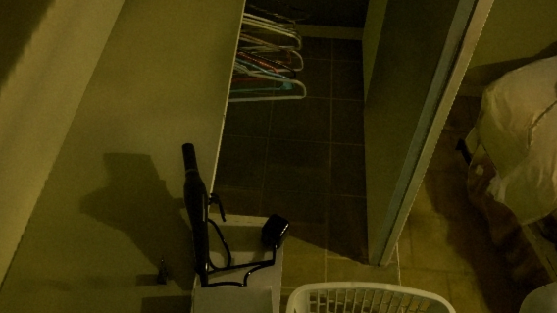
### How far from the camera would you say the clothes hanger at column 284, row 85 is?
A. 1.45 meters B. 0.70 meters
A. 1.45 meters

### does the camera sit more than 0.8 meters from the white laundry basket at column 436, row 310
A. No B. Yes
B. Yes

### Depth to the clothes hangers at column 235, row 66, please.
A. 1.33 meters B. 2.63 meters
A. 1.33 meters

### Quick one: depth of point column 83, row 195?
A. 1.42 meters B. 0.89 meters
B. 0.89 meters

